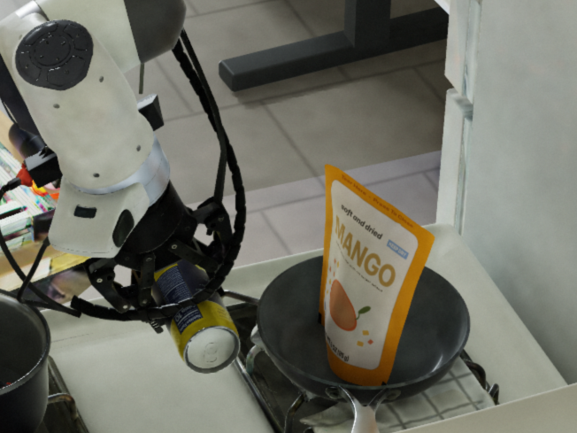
How far is the grate at <63, 397> from me, looking through this camera in m? Round it. about 2.4 m
For the point at <505, 229> and the point at <135, 176>, whose distance to the camera is larger? the point at <505, 229>
So how far is the grate at <63, 397> from the point at <467, 77> in m? Round it. about 0.6 m
distance camera the point at <304, 310>
I need it in m. Round it. about 2.5 m
What distance is there between the point at <414, 228> and the point at <304, 310> in m? Round it. about 0.2 m
